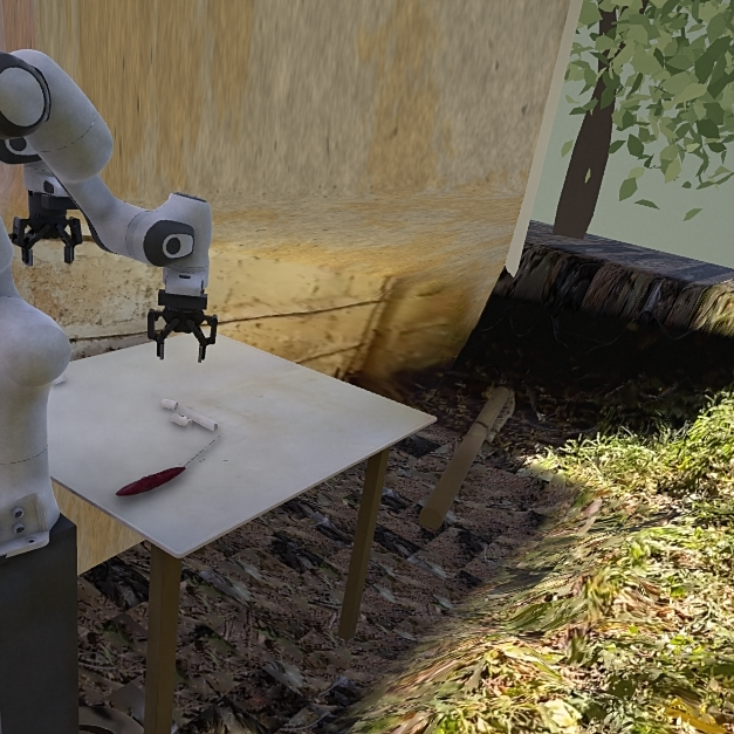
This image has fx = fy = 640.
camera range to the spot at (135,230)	117cm.
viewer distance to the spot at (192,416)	152cm.
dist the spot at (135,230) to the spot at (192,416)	50cm.
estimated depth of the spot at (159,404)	158cm.
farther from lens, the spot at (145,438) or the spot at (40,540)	The spot at (145,438).
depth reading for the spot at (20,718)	116cm.
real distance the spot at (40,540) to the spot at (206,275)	56cm.
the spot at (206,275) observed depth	130cm.
